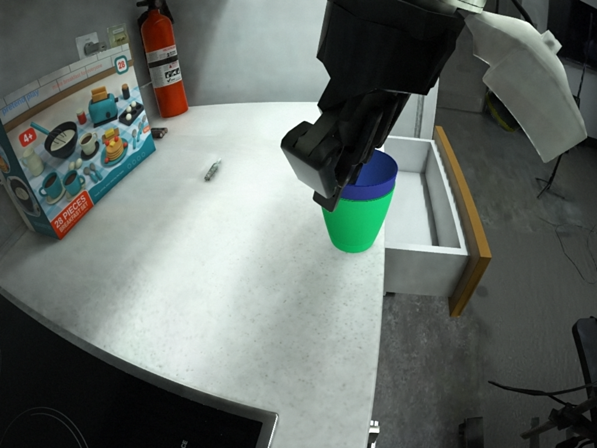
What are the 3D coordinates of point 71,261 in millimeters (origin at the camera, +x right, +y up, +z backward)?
(-317, -52, -333)

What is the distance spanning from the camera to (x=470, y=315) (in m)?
1.153

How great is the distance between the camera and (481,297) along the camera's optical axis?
1214 mm

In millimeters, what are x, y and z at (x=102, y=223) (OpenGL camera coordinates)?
(-302, 1, -395)

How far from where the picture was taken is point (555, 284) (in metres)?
1.183

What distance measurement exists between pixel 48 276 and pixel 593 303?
2.127m

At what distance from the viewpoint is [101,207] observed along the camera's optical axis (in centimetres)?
42.9

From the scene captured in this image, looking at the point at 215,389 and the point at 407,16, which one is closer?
the point at 407,16

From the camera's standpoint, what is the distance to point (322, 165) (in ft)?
0.491

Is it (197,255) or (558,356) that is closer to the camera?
(197,255)

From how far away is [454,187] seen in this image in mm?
502

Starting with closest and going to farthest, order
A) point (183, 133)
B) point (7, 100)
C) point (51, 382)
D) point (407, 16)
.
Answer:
point (407, 16), point (51, 382), point (7, 100), point (183, 133)

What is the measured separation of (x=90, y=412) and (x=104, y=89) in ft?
1.565

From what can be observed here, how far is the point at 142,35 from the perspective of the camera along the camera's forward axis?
593 mm

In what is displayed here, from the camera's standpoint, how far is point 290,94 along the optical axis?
786 mm

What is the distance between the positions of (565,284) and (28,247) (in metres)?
2.114

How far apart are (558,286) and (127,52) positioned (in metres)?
1.985
